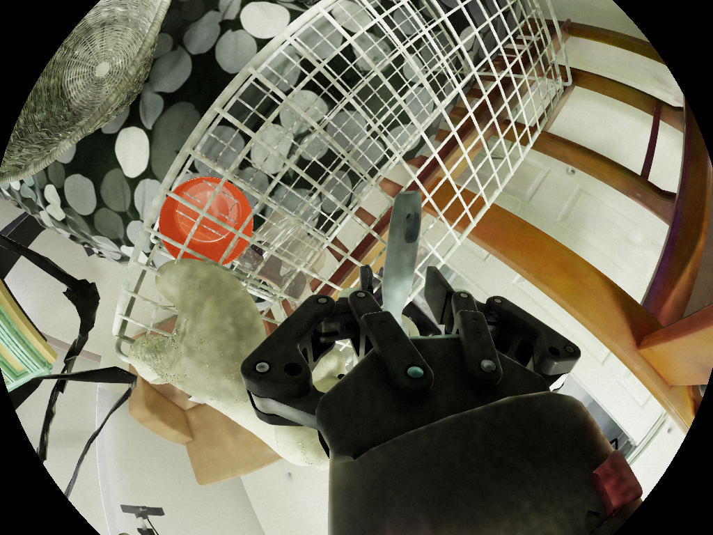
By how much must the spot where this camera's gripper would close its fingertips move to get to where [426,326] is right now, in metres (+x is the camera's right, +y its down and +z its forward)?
(0.479, 0.418, 1.596)

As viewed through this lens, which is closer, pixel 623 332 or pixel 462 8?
pixel 462 8

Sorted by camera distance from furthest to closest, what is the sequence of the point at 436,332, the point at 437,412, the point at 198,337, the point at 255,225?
the point at 436,332, the point at 255,225, the point at 198,337, the point at 437,412

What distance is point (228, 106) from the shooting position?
0.236m

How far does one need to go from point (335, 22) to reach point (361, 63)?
15.42 inches

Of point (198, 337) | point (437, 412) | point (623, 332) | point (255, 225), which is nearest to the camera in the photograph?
point (437, 412)

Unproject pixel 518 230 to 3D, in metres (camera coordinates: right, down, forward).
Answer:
(0.267, -0.061, 0.359)

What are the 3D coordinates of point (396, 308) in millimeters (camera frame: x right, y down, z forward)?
(32, 32, 199)

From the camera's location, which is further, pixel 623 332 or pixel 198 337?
pixel 623 332

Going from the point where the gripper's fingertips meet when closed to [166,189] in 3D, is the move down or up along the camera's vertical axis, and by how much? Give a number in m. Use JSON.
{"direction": "up", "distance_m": 0.051}

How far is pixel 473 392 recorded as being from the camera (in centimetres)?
6.8

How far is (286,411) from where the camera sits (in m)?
0.071

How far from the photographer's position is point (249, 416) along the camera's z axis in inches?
4.65

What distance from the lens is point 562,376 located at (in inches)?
3.01

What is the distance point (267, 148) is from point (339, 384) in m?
0.124

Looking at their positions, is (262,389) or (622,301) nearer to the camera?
(262,389)

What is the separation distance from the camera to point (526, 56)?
46.8 cm

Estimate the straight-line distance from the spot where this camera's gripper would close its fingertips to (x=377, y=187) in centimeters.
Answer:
6.5

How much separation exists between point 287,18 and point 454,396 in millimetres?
526

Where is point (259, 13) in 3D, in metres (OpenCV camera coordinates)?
(-0.165, -0.431, 0.255)

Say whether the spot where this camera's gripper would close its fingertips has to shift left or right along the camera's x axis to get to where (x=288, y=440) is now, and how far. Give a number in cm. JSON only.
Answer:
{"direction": "left", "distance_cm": 6.7}

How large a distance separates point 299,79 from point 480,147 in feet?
1.393

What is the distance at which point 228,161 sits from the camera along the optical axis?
38.3cm

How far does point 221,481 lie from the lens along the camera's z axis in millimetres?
932

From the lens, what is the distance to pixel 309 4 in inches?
10.57

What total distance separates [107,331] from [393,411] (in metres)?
1.901

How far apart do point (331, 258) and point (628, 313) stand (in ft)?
5.307
